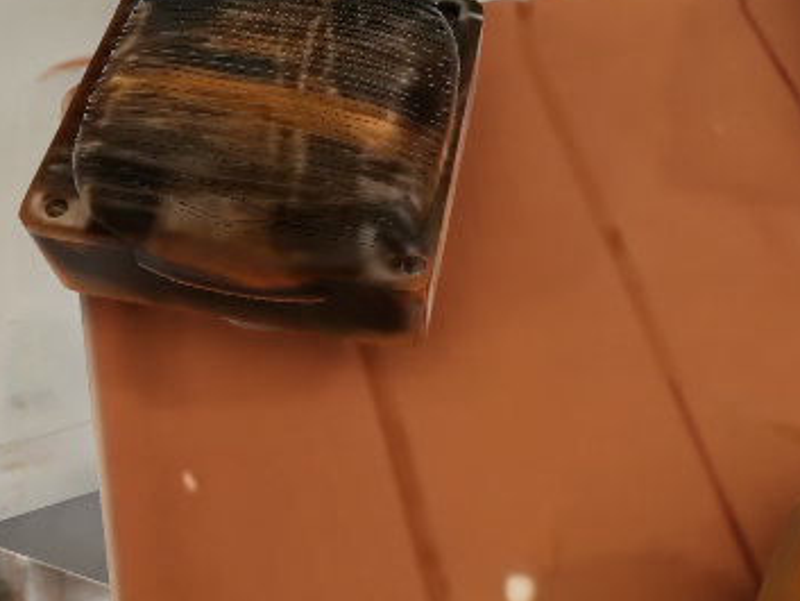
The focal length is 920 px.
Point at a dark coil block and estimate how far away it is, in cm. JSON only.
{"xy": [236, 200], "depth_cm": 16.6}
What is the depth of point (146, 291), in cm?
18.7
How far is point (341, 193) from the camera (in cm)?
16.7
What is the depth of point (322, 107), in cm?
17.2
